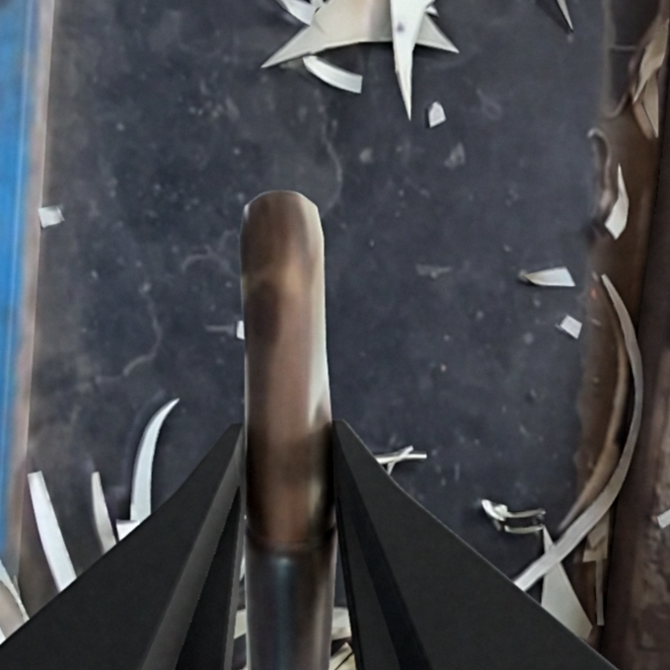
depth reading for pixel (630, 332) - 26.6 centimeters
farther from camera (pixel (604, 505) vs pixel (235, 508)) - pixel (604, 505)
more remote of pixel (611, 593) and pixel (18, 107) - pixel (611, 593)
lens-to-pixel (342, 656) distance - 23.8 centimeters
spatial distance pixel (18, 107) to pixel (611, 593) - 42.9 centimeters
